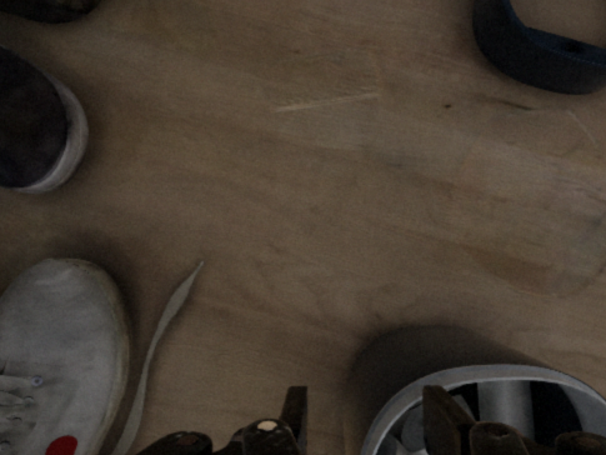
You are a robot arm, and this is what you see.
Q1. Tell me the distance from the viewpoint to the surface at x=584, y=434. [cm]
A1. about 9.0 centimetres

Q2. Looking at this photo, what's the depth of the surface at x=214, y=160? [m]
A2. about 0.281 metres

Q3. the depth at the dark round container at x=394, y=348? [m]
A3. about 0.232 metres

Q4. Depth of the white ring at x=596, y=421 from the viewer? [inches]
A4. about 7.3 inches

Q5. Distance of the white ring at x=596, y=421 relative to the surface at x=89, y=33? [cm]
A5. about 40.8 centimetres

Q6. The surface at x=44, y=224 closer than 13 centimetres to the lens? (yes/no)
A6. no

